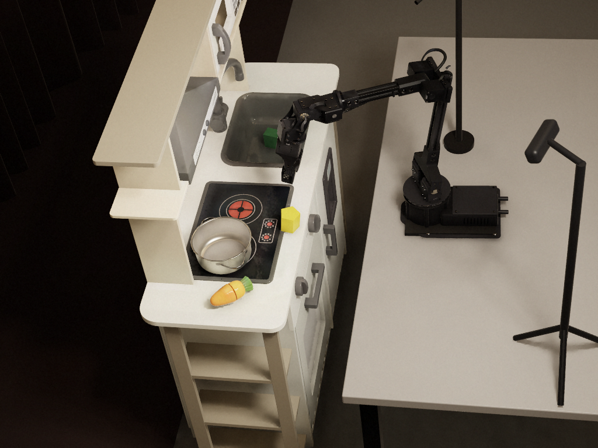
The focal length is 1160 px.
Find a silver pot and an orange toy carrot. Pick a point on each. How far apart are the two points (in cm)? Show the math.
Silver pot: pixel (229, 241), depth ≈ 234.7 cm
Orange toy carrot: pixel (232, 291), depth ≈ 221.4 cm
Offset across the image ≈ 9.6 cm
Depth offset = 234.7 − 221.4 = 13.3 cm
Straight-line distance = √(offset across the image² + depth offset²) = √(9.6² + 13.3²) = 16.4 cm
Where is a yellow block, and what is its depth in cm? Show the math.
Position in the image: (288, 213)
Edge pixels: (290, 206), (290, 233)
Span in pixels = 233 − 206 = 27 px
Real span ≈ 5.4 cm
Depth = focal length × real span / span in pixels = 1160 × 5.4 / 27 = 232.0 cm
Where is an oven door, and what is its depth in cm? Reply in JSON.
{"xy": [308, 328], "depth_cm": 256.3}
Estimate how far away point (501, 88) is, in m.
2.77
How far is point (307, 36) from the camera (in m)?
3.72
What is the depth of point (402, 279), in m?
2.39
